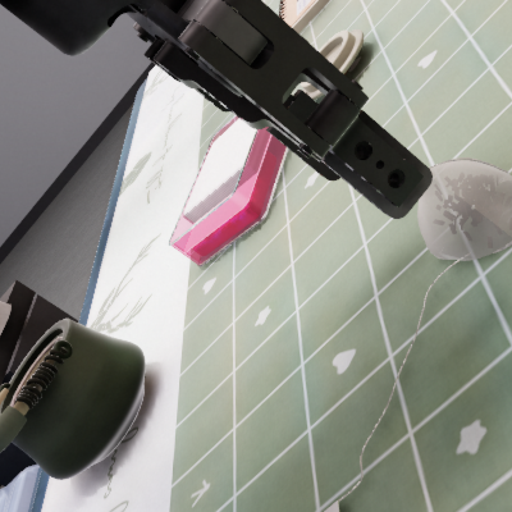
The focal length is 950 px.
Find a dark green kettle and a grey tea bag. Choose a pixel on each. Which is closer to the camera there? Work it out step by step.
Dark green kettle: pixel (94, 401), depth ≈ 55.2 cm
Grey tea bag: pixel (476, 223), depth ≈ 36.6 cm
Comparison: 36.6 < 55.2
Answer: grey tea bag
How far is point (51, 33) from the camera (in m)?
0.318
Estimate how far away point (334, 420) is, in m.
0.394
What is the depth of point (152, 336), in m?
0.652
